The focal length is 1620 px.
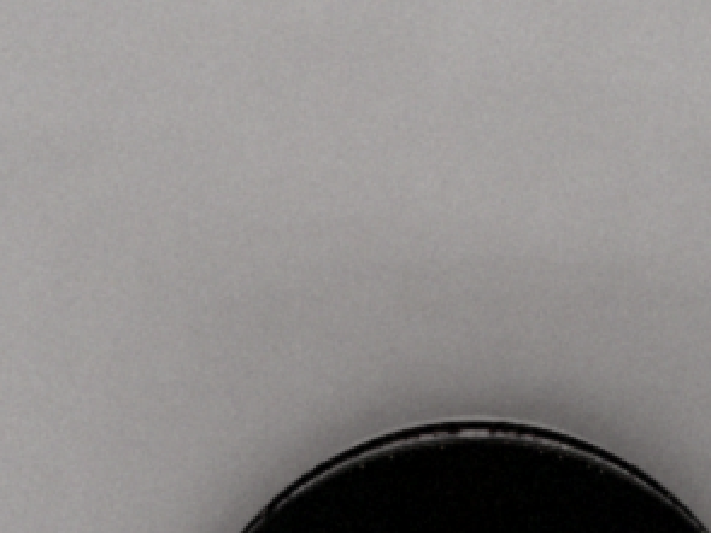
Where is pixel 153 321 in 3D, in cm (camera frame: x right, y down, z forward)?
(-1.9, 0.5, 15.5)

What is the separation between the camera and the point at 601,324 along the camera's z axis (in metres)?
0.152

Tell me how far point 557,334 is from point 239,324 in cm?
3.0

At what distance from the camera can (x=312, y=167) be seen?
0.507ft

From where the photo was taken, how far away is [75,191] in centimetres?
15.6

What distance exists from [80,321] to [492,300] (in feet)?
0.127

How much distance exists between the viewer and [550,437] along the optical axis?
0.470 ft

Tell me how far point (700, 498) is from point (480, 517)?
0.029m

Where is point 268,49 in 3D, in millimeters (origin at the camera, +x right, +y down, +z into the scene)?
(-8, -21, 155)

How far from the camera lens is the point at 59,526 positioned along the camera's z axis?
6.10 inches

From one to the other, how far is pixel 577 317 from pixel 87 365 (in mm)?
46

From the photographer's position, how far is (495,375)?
152mm

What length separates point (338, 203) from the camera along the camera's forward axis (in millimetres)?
154

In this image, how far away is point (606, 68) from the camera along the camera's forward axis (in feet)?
0.501

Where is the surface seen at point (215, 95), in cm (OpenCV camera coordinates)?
(-1.3, -1.6, 15.5)

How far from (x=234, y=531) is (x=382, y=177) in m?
0.036

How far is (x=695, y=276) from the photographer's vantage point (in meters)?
0.151
